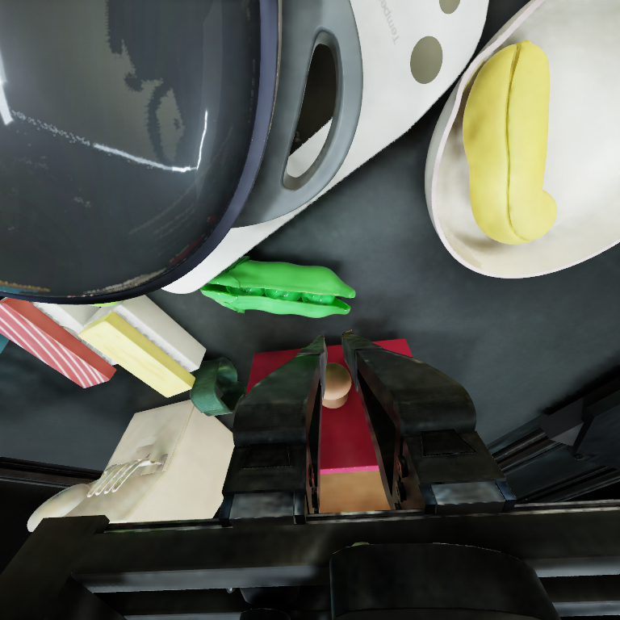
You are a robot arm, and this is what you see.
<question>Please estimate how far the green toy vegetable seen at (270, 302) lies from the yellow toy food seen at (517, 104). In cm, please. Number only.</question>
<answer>13.8</answer>
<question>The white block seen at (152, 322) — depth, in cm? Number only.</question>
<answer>18.5</answer>
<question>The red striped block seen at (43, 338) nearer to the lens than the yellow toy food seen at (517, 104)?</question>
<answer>no</answer>
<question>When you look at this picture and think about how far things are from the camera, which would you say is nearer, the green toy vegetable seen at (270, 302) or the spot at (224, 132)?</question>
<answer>spot at (224, 132)</answer>
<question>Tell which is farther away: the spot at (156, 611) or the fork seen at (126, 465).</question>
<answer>fork seen at (126, 465)</answer>
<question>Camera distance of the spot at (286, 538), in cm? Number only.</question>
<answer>5.5</answer>
